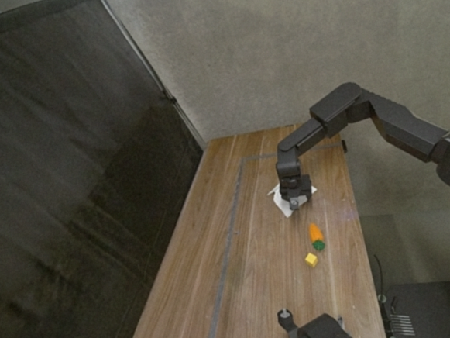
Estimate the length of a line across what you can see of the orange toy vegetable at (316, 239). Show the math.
Actual span ≈ 9.6 cm
Edge pixels: (311, 223), (321, 251)
Apparent span = √((321 − 311)² + (251 − 223)²) = 30 px
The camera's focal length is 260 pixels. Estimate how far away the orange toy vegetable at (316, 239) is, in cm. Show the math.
Distance = focal length × actual span / apparent span = 260 × 9.6 / 30 = 83.2 cm
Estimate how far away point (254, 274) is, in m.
0.864
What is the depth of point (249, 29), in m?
1.159
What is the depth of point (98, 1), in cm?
97.2
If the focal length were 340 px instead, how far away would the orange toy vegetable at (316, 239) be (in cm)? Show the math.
Distance = focal length × actual span / apparent span = 340 × 9.6 / 30 = 108.8 cm
